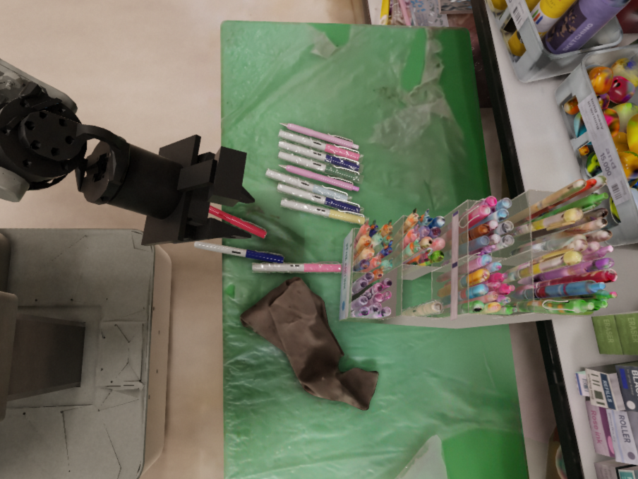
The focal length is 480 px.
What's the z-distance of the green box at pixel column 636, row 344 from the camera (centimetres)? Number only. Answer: 55.4
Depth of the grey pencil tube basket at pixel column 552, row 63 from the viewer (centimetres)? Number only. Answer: 63.7
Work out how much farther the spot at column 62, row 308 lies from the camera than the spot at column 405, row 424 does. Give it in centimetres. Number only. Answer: 23.2
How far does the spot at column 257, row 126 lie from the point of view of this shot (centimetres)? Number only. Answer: 80.5
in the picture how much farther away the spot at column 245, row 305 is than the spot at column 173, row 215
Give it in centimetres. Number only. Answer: 29.3
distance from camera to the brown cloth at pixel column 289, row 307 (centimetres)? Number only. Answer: 71.2
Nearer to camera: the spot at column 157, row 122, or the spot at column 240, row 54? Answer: spot at column 240, row 54
